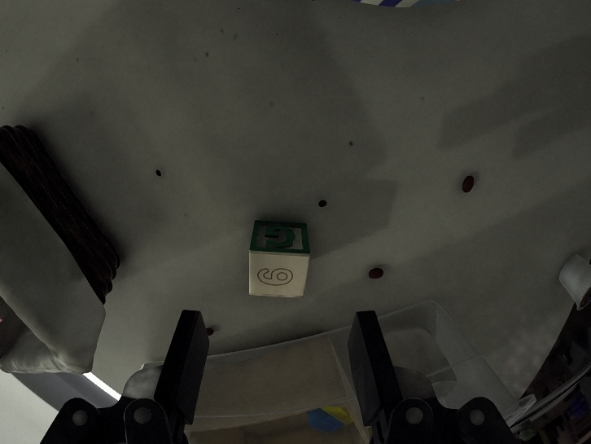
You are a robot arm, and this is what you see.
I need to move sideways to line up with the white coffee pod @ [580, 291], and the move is 29.9 centimeters right.
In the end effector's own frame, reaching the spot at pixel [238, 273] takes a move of 2.7 centimeters left, 3.2 centimeters down and 6.6 centimeters forward.
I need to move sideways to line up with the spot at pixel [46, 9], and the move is 14.1 centimeters left.
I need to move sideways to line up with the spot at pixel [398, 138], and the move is 6.3 centimeters right.
